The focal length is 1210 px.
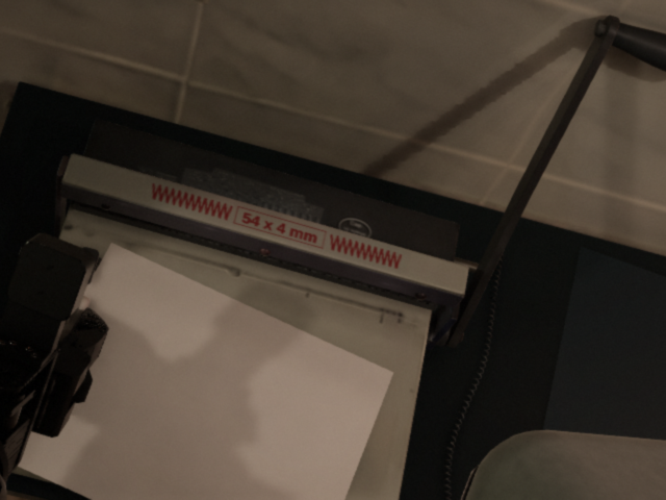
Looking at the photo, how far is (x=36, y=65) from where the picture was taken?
1.23 m

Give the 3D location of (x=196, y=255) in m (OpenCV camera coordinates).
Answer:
(-0.124, 0.005, 1.103)

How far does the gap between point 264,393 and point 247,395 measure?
1.6 centimetres

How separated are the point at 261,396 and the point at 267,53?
0.32 metres

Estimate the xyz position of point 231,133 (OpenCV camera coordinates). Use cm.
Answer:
(-10.7, -12.3, 128.3)

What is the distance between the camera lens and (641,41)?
100.3cm

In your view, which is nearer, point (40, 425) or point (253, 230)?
point (40, 425)

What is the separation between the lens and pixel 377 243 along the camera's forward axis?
106.8 cm

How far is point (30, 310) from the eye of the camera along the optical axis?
0.82 meters

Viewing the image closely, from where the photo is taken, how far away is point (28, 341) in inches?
32.68

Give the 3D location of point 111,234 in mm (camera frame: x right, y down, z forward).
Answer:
(-199, -14, 1093)

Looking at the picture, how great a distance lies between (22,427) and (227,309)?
0.31 metres

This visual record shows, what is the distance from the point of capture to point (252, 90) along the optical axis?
3.947 feet

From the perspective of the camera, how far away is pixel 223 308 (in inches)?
42.78

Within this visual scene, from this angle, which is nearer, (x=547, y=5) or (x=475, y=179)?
(x=547, y=5)

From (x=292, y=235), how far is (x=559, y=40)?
286 millimetres

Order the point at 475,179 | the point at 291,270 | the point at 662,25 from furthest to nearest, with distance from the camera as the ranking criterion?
the point at 475,179
the point at 291,270
the point at 662,25

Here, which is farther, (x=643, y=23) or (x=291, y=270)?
(x=291, y=270)

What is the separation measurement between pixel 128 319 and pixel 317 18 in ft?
1.03

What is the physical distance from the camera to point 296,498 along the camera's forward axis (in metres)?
1.03

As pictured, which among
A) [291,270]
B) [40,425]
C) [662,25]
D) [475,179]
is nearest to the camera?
[40,425]

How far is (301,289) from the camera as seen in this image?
1.11m

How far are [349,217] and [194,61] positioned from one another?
217mm
